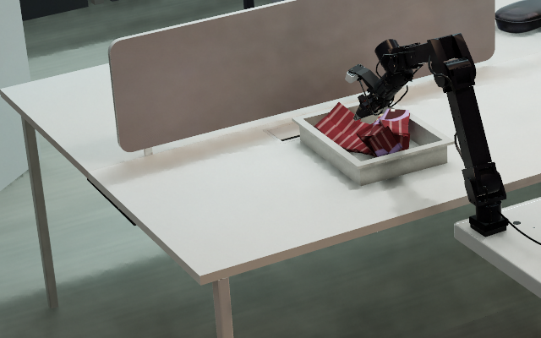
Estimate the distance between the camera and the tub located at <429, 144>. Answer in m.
4.1 m
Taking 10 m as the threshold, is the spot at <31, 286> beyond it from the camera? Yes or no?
no
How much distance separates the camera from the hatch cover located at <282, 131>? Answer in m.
4.4 m
